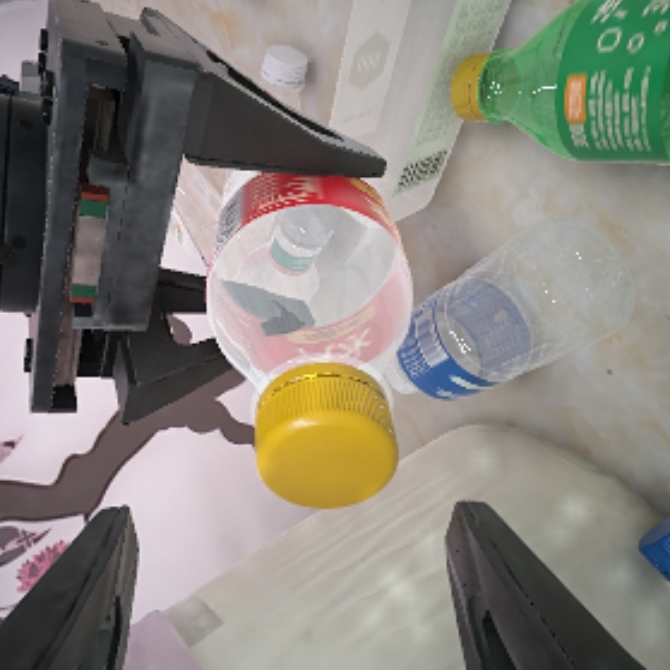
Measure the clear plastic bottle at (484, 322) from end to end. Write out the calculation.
Real span ~ 12.9 cm
Edges: (396, 367), (621, 255)
Span in the image = sqrt((621 - 396)**2 + (367 - 255)**2) = 251 px
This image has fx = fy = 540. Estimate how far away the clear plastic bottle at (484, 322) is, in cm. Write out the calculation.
Distance from the camera = focal length * real span / span in the image = 540 * 12.9 / 251 = 27.8 cm
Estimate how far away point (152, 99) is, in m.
0.112
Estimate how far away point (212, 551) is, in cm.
63.2
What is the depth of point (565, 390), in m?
0.317
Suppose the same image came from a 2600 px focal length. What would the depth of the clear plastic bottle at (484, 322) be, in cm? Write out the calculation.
Distance from the camera = focal length * real span / span in the image = 2600 * 12.9 / 251 = 133.6 cm
